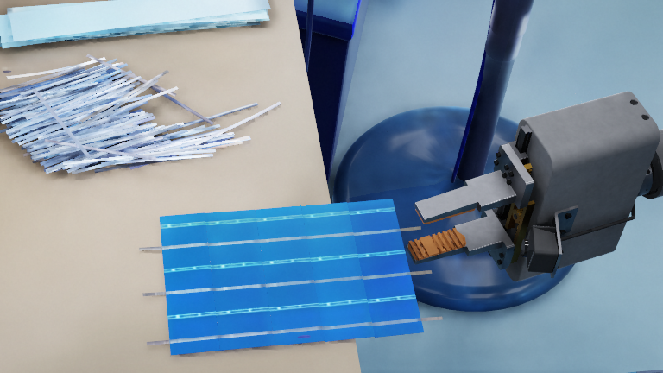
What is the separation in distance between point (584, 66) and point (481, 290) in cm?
53.1

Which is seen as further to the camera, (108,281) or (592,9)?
(592,9)

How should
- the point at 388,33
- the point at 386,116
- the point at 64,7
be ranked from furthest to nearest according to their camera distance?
the point at 388,33, the point at 386,116, the point at 64,7

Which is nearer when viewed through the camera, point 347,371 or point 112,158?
point 347,371

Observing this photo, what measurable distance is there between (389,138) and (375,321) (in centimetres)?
107.2

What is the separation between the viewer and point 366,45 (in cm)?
201.3

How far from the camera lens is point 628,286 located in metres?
1.74

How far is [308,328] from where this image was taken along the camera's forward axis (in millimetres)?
765

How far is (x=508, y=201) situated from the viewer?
0.82 metres

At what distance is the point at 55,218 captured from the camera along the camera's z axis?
2.652 ft

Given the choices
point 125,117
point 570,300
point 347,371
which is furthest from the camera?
point 570,300

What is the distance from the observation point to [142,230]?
80.8cm

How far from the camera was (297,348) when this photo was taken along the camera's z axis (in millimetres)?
758

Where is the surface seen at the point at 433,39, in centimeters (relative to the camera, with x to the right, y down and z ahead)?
(17.1, -24.6, 203.5)

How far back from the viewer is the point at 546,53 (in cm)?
203.4

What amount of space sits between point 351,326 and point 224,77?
9.27 inches

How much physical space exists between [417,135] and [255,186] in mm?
1013

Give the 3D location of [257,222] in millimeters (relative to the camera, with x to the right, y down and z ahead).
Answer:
(-49, 24, 818)

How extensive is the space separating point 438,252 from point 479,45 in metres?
1.24

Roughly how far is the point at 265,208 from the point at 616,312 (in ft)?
3.27

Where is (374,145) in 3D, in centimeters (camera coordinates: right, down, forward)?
(6.4, -6.1, 182.4)

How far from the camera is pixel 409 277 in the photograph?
79.7 centimetres

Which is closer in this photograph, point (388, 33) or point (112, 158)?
point (112, 158)
